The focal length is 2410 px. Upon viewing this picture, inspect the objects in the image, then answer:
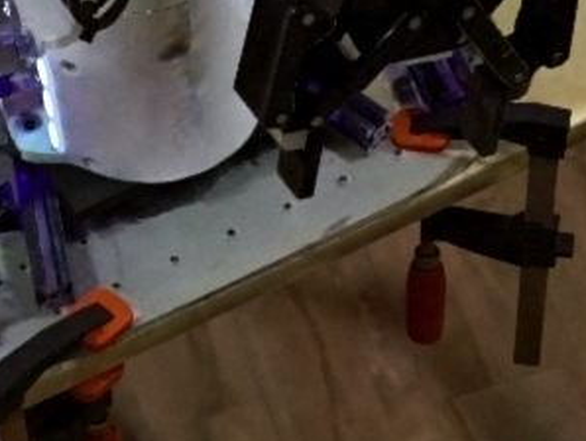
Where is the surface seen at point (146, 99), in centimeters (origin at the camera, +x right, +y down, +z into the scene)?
(-8.7, -7.2, 144.4)

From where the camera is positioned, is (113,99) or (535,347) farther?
(535,347)

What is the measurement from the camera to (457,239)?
1.61 m

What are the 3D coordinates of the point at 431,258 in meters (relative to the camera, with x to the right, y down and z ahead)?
(0.094, 0.026, 1.629)

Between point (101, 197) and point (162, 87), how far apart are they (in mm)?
87

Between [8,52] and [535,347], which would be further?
[535,347]

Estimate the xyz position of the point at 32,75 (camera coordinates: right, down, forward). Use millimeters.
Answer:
(-160, -89, 1490)

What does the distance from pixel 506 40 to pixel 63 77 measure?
19.56 inches

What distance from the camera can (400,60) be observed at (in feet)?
3.24

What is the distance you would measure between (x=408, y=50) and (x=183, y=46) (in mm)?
450

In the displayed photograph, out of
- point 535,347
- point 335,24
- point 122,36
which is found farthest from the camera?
point 535,347

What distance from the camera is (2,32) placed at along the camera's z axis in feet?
4.93

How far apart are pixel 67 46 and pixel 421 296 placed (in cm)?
34.6

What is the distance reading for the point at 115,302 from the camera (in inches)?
57.61

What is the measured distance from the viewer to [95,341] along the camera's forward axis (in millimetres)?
1447

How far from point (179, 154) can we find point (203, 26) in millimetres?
97

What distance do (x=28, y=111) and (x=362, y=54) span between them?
57.6 centimetres

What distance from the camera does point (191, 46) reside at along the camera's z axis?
1423mm

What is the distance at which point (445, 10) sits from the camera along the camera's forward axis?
97.9cm

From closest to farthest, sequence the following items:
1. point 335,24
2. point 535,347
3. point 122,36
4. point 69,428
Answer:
point 335,24 < point 122,36 < point 69,428 < point 535,347

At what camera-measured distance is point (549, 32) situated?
1.02m

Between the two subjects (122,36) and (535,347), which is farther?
(535,347)

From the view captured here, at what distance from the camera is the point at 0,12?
4.907 feet
